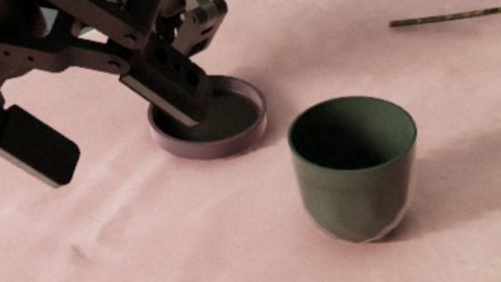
Query: Teleop here, how wide is the dark cup so I can set the jaws (cm)? Return JSON.
Result: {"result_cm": 7.3}
Query: What's the distance from my viewpoint to the dark cup (cm)? Return JSON.
Result: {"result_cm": 77.2}
